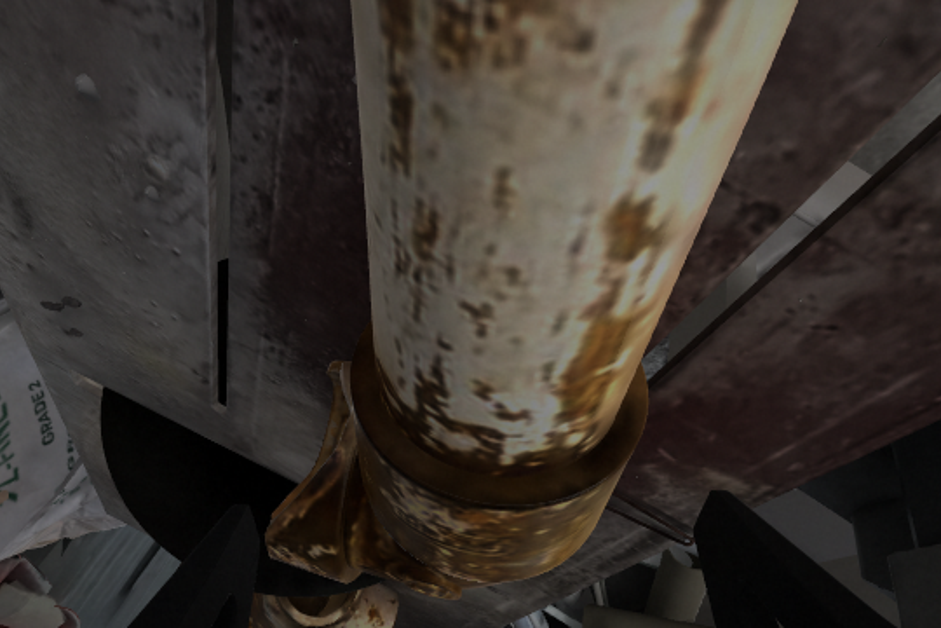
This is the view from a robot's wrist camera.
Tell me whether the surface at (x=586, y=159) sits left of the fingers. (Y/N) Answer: N
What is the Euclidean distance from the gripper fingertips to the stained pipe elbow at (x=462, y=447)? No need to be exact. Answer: about 3 centimetres
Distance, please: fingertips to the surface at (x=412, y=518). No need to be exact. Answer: about 6 centimetres
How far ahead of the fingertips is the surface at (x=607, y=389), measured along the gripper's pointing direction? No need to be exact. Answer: about 3 centimetres
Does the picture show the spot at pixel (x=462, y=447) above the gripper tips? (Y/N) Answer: Y
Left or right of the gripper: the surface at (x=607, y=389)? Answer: right
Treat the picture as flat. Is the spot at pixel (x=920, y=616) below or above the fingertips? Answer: below
